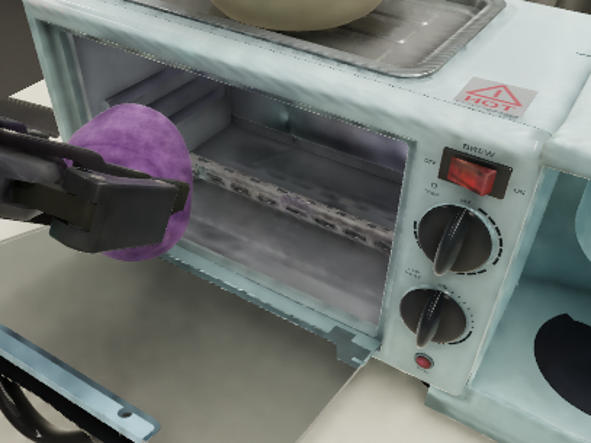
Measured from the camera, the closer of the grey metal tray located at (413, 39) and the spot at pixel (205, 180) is the grey metal tray located at (413, 39).
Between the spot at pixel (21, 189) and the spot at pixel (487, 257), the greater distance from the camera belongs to the spot at pixel (487, 257).
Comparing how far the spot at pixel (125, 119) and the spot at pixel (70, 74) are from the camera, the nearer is the spot at pixel (125, 119).
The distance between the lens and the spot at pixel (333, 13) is 321 mm.
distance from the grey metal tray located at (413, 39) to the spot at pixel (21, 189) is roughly 226 mm
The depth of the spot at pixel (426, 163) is 263 mm.
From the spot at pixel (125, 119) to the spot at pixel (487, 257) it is 193 mm.
